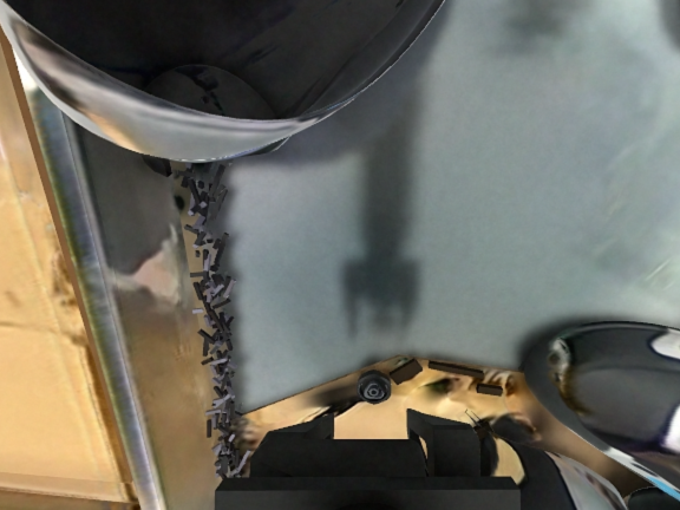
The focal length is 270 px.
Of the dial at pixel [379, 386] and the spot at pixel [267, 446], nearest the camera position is the spot at pixel [267, 446].
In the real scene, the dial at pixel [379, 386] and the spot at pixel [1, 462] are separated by 15.6 in, point to point.
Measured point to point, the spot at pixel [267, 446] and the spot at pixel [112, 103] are 5.4 in apart.
